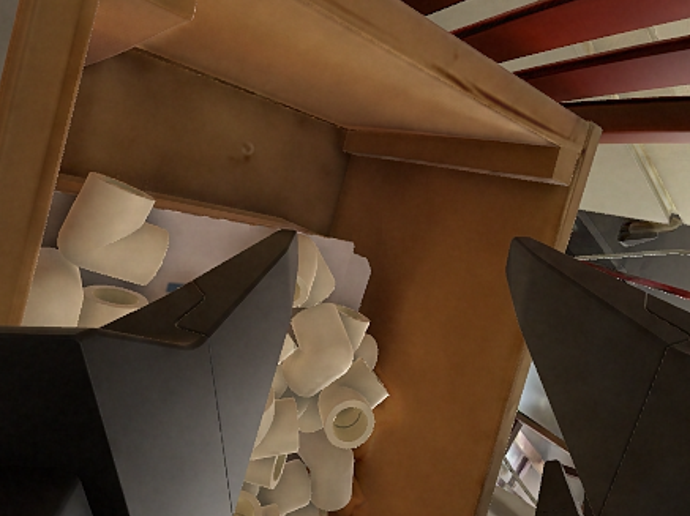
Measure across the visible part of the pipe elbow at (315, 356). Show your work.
True span ≈ 5.0 cm
Edge pixels: (298, 313), (326, 384)
Apparent span = √((326 - 298)² + (384 - 313)²) = 76 px
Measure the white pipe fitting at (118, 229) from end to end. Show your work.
True span ≈ 4.9 cm
Edge pixels: (99, 272), (137, 189)
Apparent span = √((137 - 99)² + (272 - 189)²) = 91 px
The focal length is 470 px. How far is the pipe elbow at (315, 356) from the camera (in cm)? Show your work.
Distance from the camera = focal length × true span / apparent span = 470 × 5.0 / 76 = 30.9 cm
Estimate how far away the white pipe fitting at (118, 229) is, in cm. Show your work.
Distance from the camera = focal length × true span / apparent span = 470 × 4.9 / 91 = 25.3 cm
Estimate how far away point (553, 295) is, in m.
0.090
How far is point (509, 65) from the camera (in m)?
0.516
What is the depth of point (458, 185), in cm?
37.9
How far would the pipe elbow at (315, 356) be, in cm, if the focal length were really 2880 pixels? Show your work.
Distance from the camera = focal length × true span / apparent span = 2880 × 5.0 / 76 = 189.5 cm
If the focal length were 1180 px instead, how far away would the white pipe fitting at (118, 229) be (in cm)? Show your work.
Distance from the camera = focal length × true span / apparent span = 1180 × 4.9 / 91 = 63.5 cm
